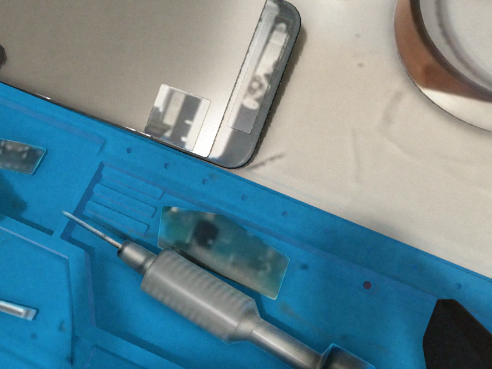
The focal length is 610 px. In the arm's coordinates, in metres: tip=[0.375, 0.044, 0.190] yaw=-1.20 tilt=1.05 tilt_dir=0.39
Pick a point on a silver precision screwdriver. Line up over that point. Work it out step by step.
Silver precision screwdriver: pixel (171, 283)
Going straight down, the gripper lands at: (194, 349)
Gap right in the picture: about -0.007 m
Gap up in the picture: about 0.019 m
Picture right, in the arm's axes = (cos(yaw), sin(yaw)) = (cos(-1.20), sin(-1.20)) = (0.362, -0.932)
Picture up, in the arm's axes = (-sin(yaw), cos(yaw)) = (0.932, 0.362)
Move = gap right * picture right + gap up * picture up = -0.007 * (0.362, -0.932) + 0.019 * (0.932, 0.362) = (0.015, 0.013) m
Target = tip + move = (0.375, 0.044) + (0.015, 0.013) = (0.390, 0.057) m
Length of the move = sqrt(0.015^2 + 0.013^2) = 0.01985 m
Already lined up (within 0.02 m)? 0.01985 < 0.02, so yes
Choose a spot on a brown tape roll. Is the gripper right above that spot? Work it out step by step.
Brown tape roll: pixel (448, 85)
Going straight down, the gripper lands at: (194, 349)
Gap right in the picture: about 0.091 m
Gap up in the picture: about 0.089 m
Picture right, in the arm's axes = (cos(yaw), sin(yaw)) = (cos(-1.20), sin(-1.20)) = (0.362, -0.932)
Picture up, in the arm's axes = (-sin(yaw), cos(yaw)) = (0.932, 0.362)
Move = gap right * picture right + gap up * picture up = 0.091 * (0.362, -0.932) + 0.089 * (0.932, 0.362) = (0.116, -0.053) m
Target = tip + move = (0.375, 0.044) + (0.116, -0.053) = (0.491, -0.009) m
Length of the move = sqrt(0.116^2 + (-0.053)^2) = 0.128 m
Lined up (within 0.02 m)? 0.128 >= 0.02, so no
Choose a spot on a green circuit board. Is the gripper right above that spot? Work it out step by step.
Green circuit board: pixel (221, 249)
Going straight down, the gripper lands at: (194, 349)
Gap right in the picture: about 0.009 m
Gap up in the picture: about 0.032 m
Picture right, in the arm's axes = (cos(yaw), sin(yaw)) = (cos(-1.20), sin(-1.20)) = (0.362, -0.932)
Picture up, in the arm's axes = (-sin(yaw), cos(yaw)) = (0.932, 0.362)
Move = gap right * picture right + gap up * picture up = 0.009 * (0.362, -0.932) + 0.032 * (0.932, 0.362) = (0.033, 0.003) m
Target = tip + move = (0.375, 0.044) + (0.033, 0.003) = (0.408, 0.047) m
Length of the move = sqrt(0.033^2 + 0.003^2) = 0.033 m
Lined up (within 0.02 m)? 0.033 >= 0.02, so no
